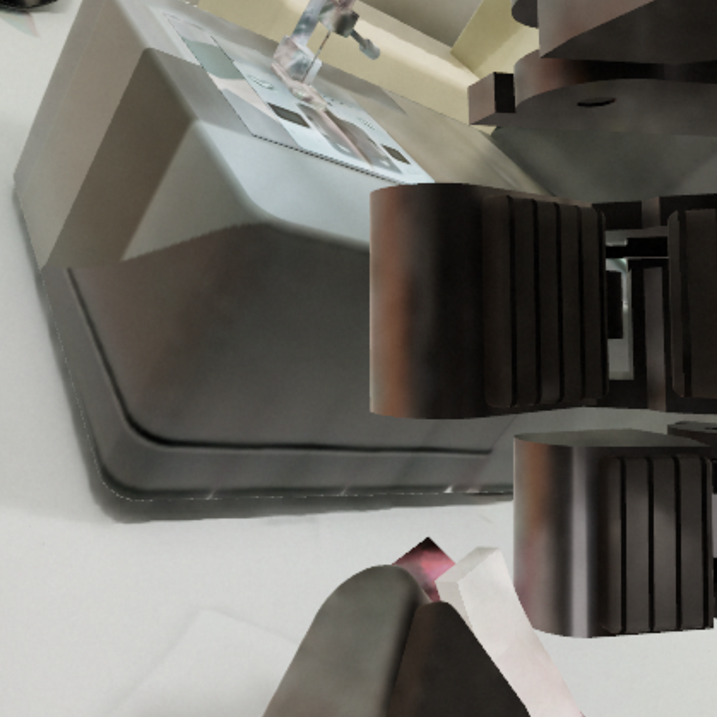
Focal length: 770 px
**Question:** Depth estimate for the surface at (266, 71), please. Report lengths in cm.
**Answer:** 26.9 cm

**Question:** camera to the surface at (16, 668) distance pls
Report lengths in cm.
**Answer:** 17.5 cm

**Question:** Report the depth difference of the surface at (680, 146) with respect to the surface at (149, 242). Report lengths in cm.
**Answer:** 13.5 cm

